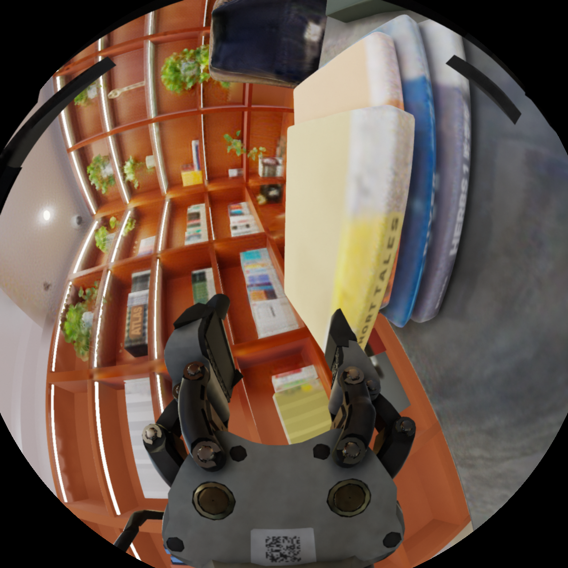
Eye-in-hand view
**Question:** Estimate the distance from the camera to the point at <435, 404>. I need it in meters. Number only.
**Answer:** 0.148

**Question:** What is the depth value of the point at <379, 225>? I need it in meters. Number only.
**Answer:** 0.106

**Question:** Along the viewing direction, how far away is the pale yellow book seen at <333, 237>? I need it in meters. Number only.
**Answer:** 0.154

**Question:** Tell which is farther away: the point at <442, 396> or the point at <337, 60>.
**Answer:** point at <442, 396>

**Question:** depth of the point at <443, 402>
I need it in meters. Number only.
**Answer:** 0.138

**Question:** Does the point at <495, 214> sit beyond the 0.2 m mark from the camera?
**Answer:** no

